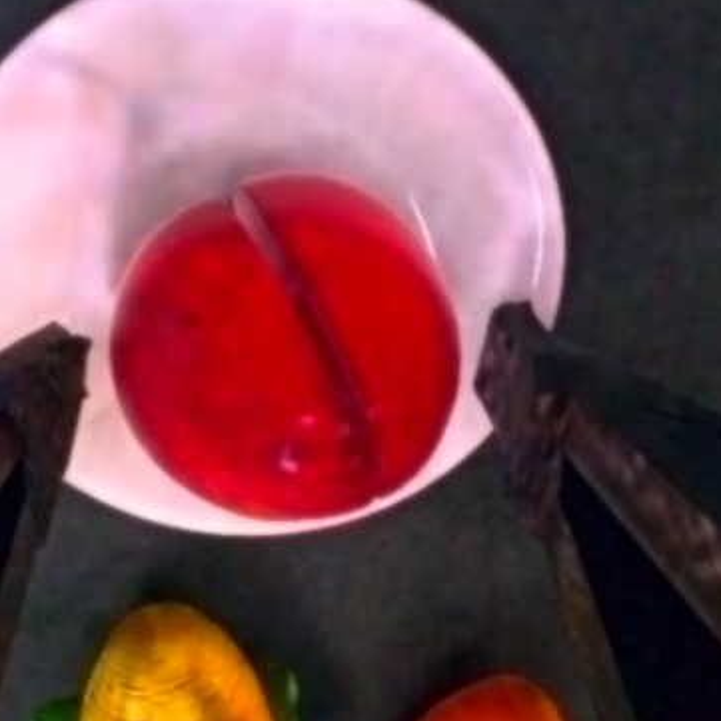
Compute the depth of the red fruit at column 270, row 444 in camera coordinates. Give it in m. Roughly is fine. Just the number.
0.10
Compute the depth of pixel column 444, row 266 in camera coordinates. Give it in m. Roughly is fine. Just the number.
0.14
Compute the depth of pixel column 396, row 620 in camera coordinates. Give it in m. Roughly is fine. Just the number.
0.19
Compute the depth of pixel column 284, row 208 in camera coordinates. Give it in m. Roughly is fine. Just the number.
0.11
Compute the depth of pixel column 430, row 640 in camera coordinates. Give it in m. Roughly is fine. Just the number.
0.19
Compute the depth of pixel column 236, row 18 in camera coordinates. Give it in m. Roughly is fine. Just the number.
0.11
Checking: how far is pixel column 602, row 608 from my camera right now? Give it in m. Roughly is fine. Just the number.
0.11
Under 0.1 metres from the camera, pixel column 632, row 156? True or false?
false
